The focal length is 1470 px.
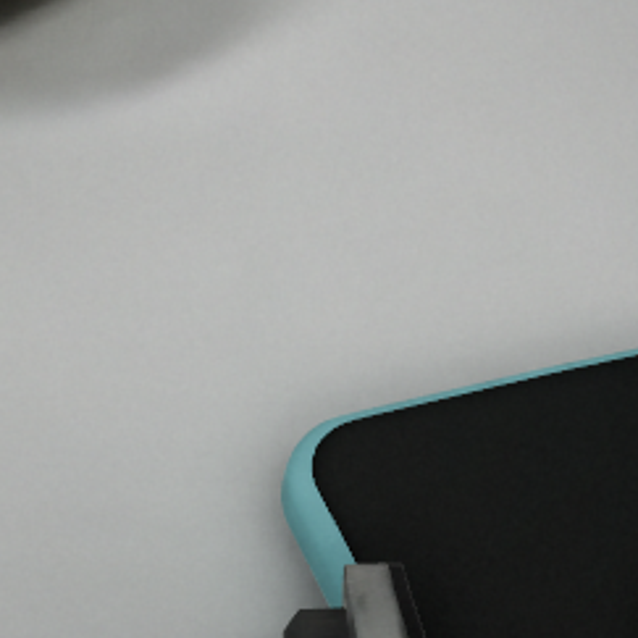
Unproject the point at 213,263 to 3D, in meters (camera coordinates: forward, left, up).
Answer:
(0.216, 0.015, 0.008)

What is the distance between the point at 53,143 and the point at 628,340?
9.2 centimetres

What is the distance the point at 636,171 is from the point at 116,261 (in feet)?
0.299

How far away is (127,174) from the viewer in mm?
224

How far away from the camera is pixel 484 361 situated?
0.214 meters

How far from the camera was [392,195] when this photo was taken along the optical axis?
9.17 inches

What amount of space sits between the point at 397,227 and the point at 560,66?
0.055 m

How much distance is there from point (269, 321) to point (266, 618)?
0.158 ft

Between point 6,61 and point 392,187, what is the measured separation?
65 mm

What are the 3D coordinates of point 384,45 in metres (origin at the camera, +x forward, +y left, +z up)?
(0.258, -0.011, 0.047)

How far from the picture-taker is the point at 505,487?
0.609 ft

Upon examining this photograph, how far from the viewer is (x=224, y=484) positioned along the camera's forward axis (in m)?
0.190

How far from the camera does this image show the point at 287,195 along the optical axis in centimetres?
22.8

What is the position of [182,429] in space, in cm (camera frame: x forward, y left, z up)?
(19.5, 1.8, -1.5)

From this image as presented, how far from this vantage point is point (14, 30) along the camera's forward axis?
0.792 feet

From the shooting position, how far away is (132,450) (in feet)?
0.627

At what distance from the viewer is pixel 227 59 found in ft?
0.811

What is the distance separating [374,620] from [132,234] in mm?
89
